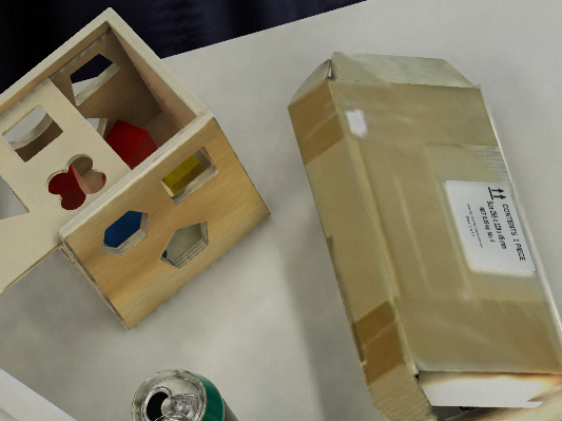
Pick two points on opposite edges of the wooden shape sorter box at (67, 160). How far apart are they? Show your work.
Real size ≈ 19.5 cm
Opposite edges: (8, 88), (175, 293)
Apparent size = √((175 - 8)² + (293 - 88)²) = 264 px
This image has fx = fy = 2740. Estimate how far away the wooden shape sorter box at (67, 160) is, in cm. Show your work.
Depth = focal length × real size / apparent size = 2740 × 19.5 / 264 = 202.4 cm
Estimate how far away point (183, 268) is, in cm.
201.7
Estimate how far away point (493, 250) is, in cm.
188.8
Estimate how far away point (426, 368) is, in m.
1.799
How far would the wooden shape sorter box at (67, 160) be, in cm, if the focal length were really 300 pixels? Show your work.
Depth = focal length × real size / apparent size = 300 × 19.5 / 264 = 22.2 cm
